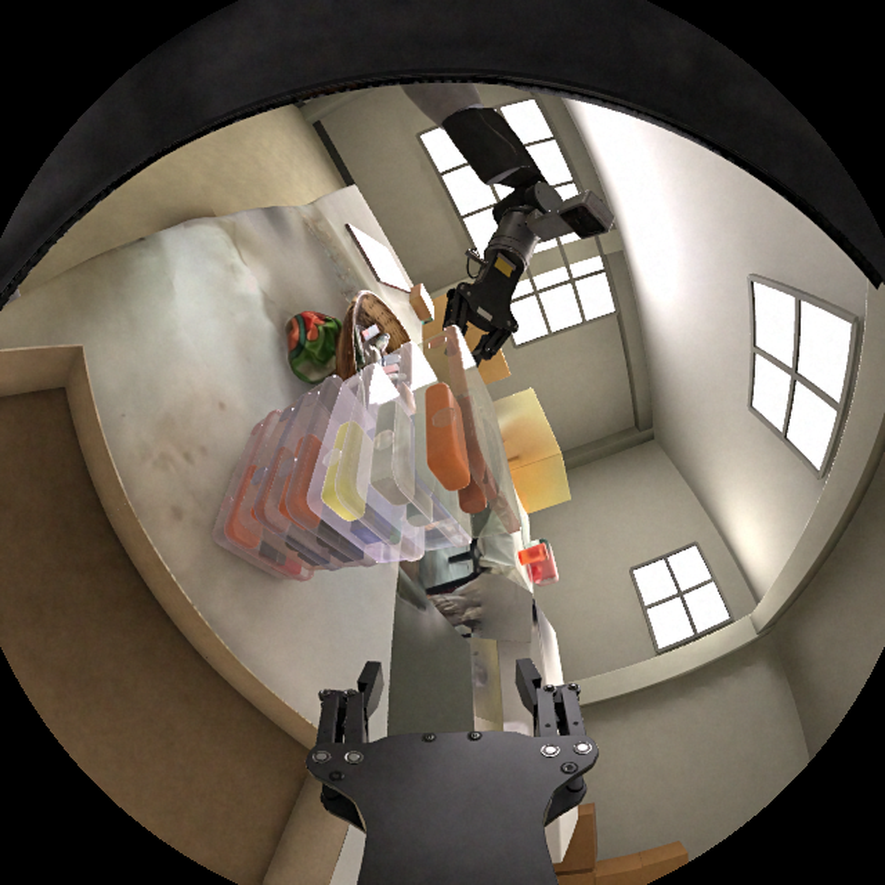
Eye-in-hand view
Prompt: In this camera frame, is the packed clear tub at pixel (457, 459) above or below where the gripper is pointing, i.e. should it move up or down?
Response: up

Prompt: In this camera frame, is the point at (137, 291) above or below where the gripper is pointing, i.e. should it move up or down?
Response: up

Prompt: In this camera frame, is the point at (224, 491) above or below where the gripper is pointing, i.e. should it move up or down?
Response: up

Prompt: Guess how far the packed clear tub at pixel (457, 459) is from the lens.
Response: roughly 18.4cm

